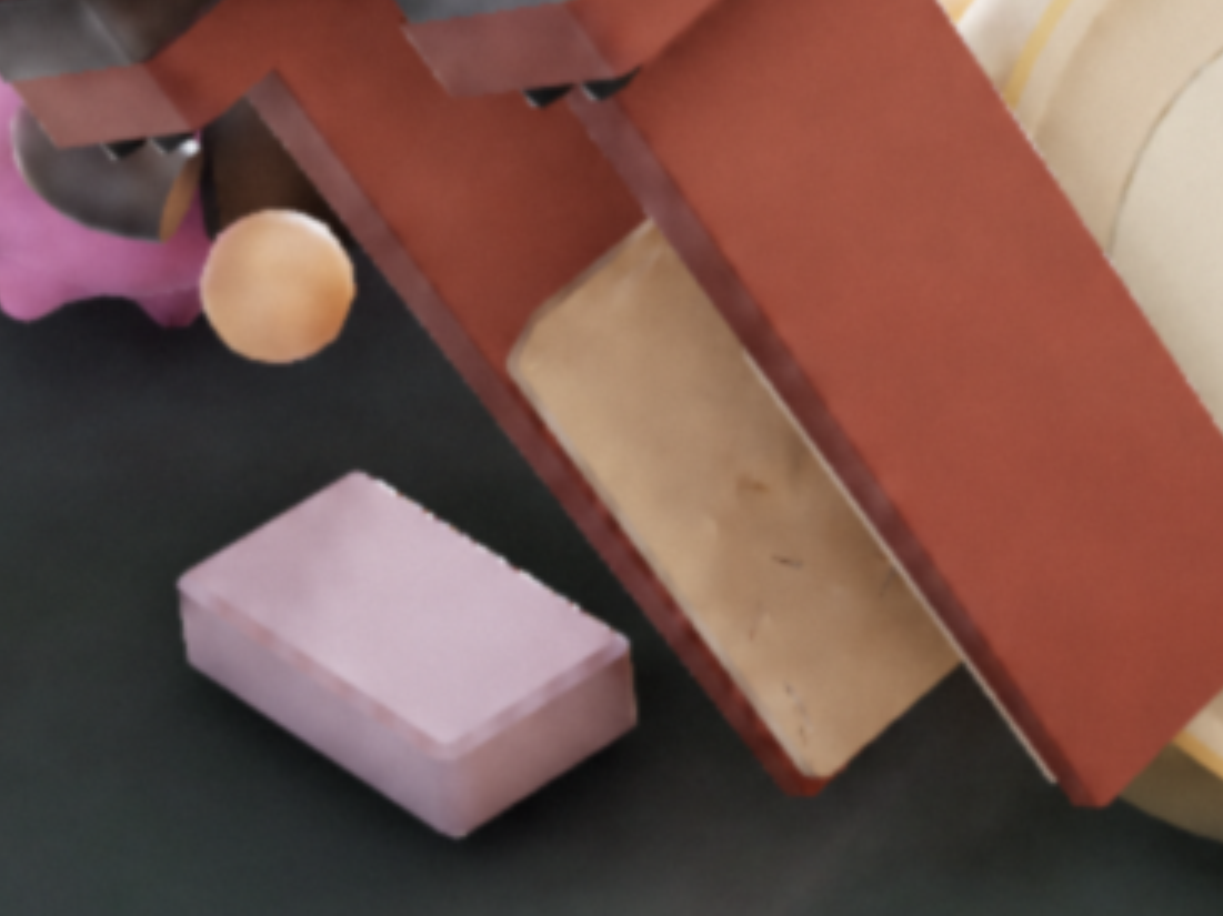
Q: How wide do my fingers need to spread to hold the pale pink eraser at pixel (x=304, y=594)? Don't use digits.
A: twenty-one millimetres
